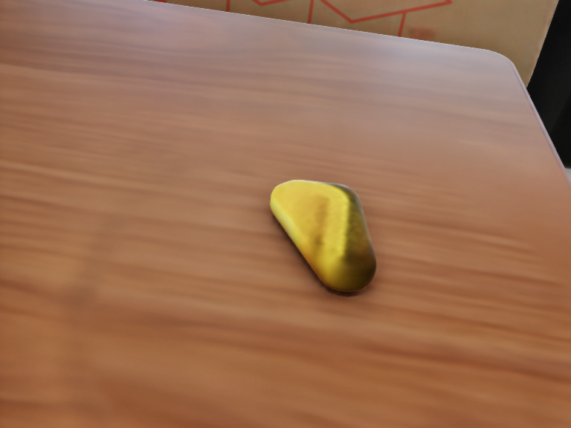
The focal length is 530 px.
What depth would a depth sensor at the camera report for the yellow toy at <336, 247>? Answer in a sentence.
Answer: That's 13.7 cm.
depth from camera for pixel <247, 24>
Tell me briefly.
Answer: Looks like 27.0 cm.
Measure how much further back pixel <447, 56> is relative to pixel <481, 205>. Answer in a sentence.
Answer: Pixel <447, 56> is 9.0 cm farther back.
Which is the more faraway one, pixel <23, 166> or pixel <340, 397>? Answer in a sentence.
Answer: I'd go with pixel <23, 166>.
